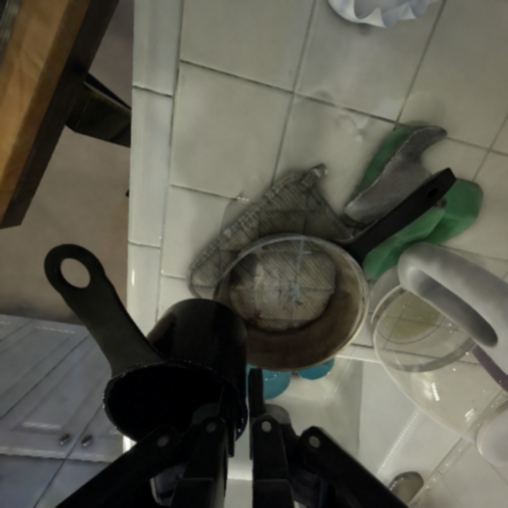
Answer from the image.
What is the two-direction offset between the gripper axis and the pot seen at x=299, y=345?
6.3 centimetres to the right and 4.4 centimetres down
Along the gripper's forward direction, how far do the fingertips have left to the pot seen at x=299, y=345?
about 12.2 centimetres
